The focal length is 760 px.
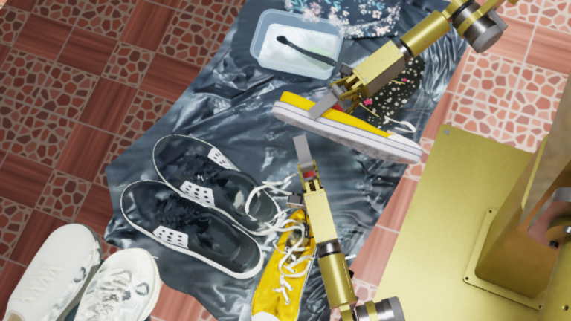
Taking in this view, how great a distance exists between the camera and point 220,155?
1.614 meters

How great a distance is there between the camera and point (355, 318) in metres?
1.282

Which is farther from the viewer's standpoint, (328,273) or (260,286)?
(260,286)

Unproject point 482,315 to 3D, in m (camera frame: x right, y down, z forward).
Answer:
(0.419, 0.330, 1.613)

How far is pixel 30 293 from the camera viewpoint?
142.6cm

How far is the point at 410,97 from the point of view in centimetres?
166.5

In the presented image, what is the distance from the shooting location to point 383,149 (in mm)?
1380

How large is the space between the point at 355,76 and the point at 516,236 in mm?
411

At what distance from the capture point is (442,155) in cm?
174.2

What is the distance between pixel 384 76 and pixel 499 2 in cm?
25.3

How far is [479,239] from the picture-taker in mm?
1656

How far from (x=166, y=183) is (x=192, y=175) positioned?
0.297 feet

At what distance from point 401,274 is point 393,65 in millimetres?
495

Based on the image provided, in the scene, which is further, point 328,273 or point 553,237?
point 328,273

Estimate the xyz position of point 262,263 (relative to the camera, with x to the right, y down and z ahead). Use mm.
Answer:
(-48, 211, 1550)

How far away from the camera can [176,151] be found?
5.304 ft
